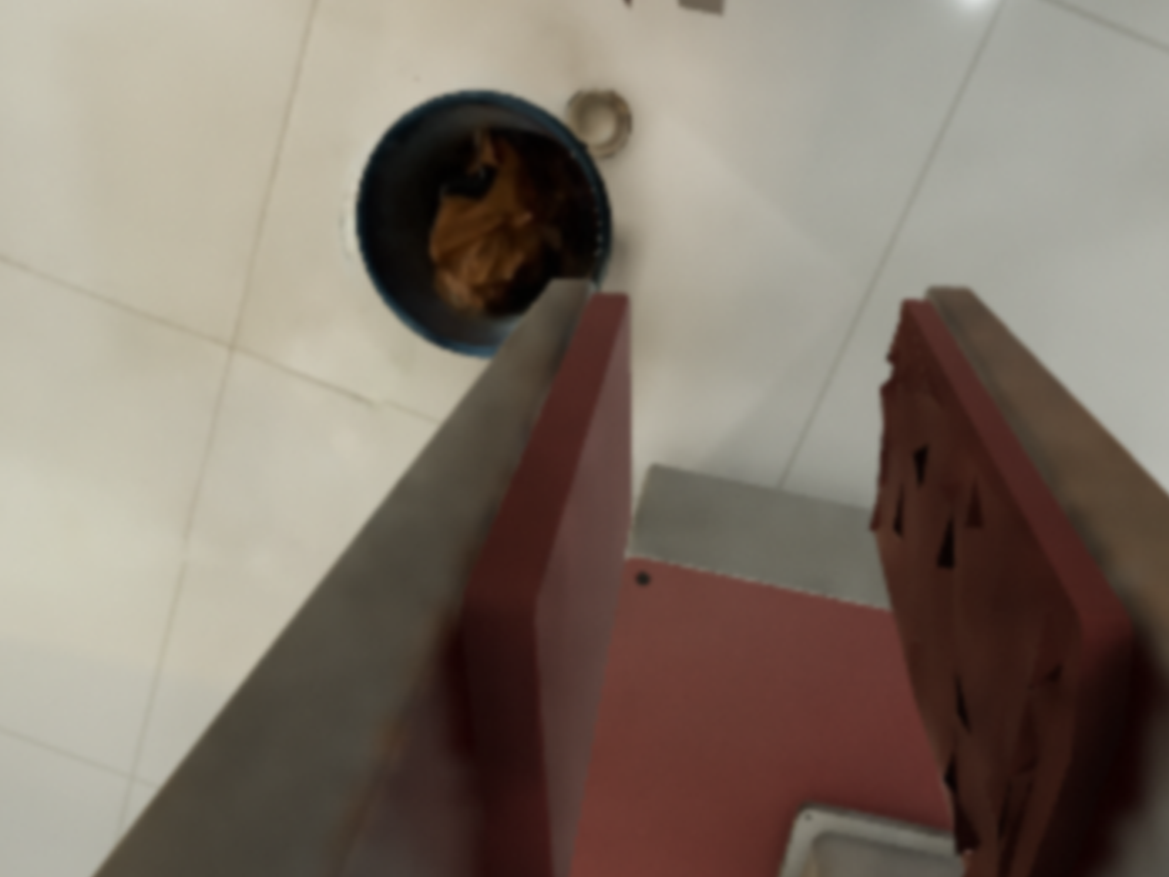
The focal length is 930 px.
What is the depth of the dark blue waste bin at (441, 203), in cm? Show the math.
Actual size ≈ 21.9 cm
Edge pixels: (372, 283), (587, 149)
Apparent size = √((587 - 372)² + (283 - 149)²) = 253 px
Distance from the camera = focal length · actual size / apparent size = 930 · 21.9 / 253 = 80.5 cm
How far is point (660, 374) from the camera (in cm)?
104.3
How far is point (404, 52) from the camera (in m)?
0.961
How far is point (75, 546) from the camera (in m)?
1.161
